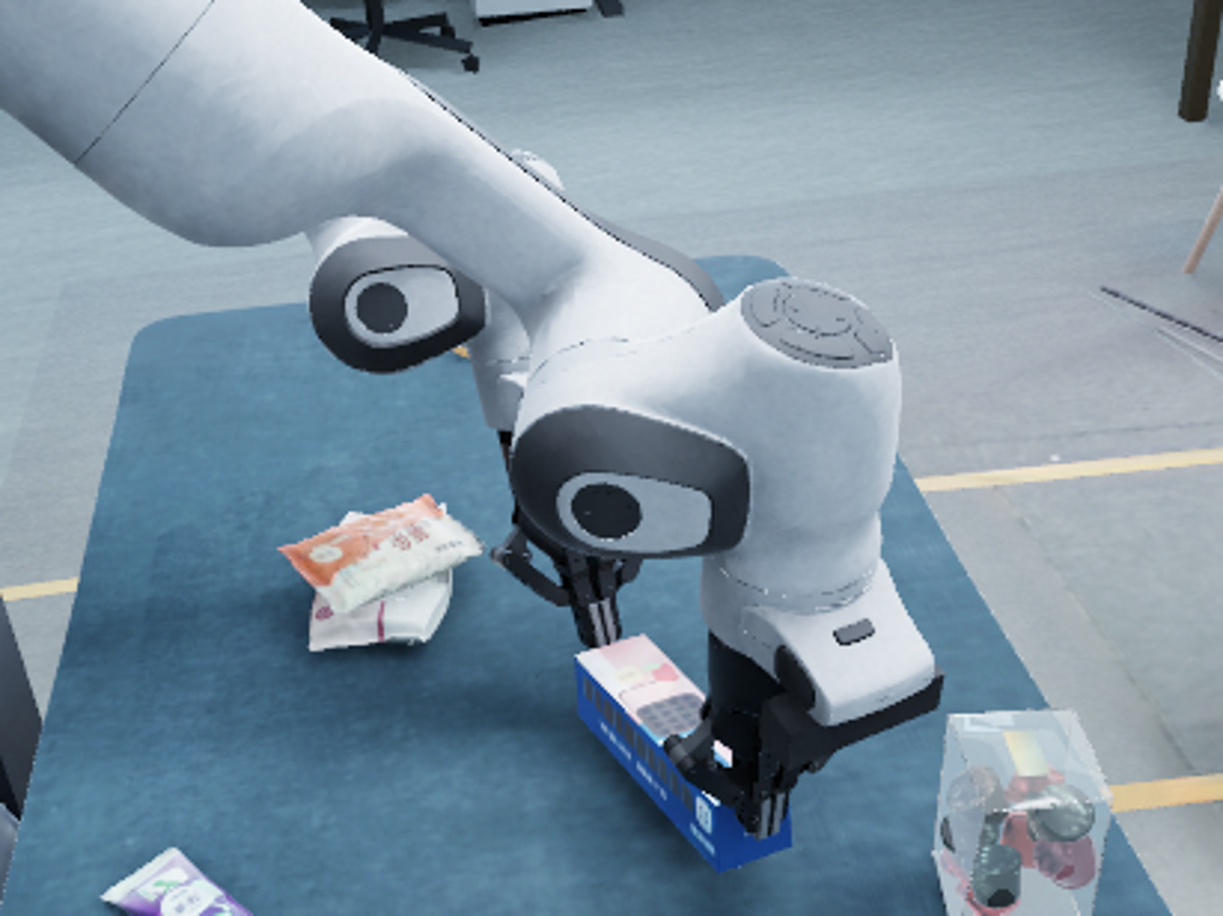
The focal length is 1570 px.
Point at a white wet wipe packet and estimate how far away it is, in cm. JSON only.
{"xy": [397, 623], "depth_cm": 118.8}
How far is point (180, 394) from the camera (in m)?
1.557
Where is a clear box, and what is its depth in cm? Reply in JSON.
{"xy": [998, 771], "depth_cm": 89.8}
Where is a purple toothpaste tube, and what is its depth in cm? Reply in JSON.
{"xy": [153, 893], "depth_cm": 97.2}
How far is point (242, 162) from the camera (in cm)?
61.0
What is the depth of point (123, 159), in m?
0.606
